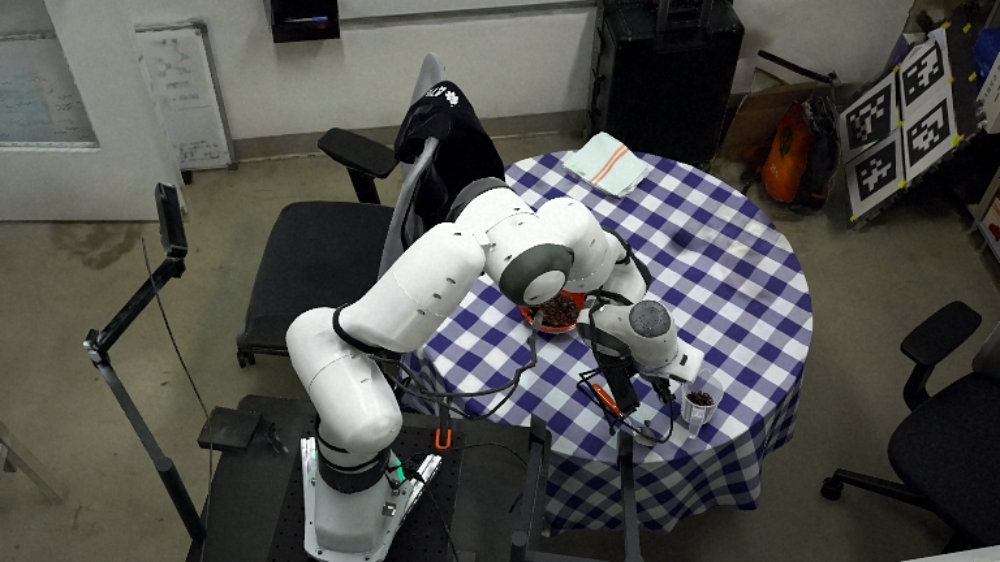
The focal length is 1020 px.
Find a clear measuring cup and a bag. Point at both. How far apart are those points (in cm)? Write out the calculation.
Clear measuring cup: pixel (695, 415), depth ≈ 202.4 cm
Bag: pixel (802, 168), depth ≈ 329.7 cm
Offset in the image plane ≈ 86.7 cm
Depth offset = 329.7 - 202.4 = 127.3 cm
Distance = √(offset in the image plane² + depth offset²) = √(86.7² + 127.3²) = 154.0 cm
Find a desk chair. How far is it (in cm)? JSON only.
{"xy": [960, 448], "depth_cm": 238.0}
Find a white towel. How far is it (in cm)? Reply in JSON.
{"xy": [612, 168], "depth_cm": 253.5}
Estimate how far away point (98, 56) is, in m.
2.908
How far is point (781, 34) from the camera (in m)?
3.554
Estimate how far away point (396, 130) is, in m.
3.627
